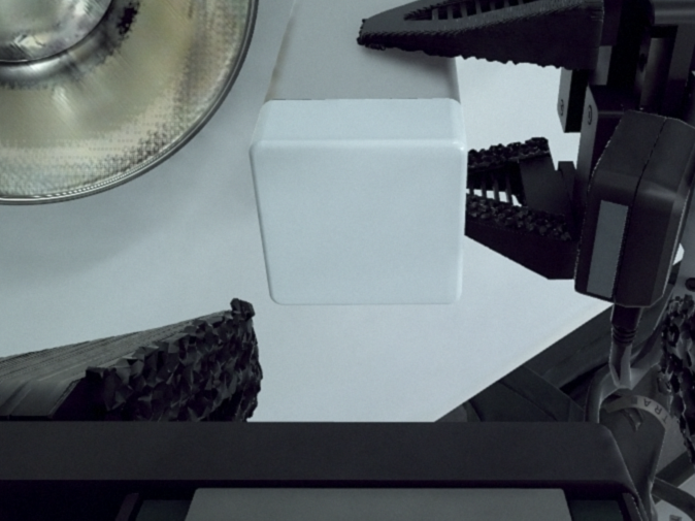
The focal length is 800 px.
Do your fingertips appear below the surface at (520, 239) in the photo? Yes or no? yes
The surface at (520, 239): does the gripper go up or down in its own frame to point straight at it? down
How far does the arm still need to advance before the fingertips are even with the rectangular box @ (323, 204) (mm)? 76 mm
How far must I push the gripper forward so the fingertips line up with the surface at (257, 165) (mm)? 72 mm
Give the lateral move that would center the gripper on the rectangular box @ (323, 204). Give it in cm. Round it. 3 cm left
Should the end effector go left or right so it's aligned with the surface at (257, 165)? left
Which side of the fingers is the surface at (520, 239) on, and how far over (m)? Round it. 0.03 m right
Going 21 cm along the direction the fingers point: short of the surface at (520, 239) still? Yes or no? no
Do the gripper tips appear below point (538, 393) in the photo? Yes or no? no
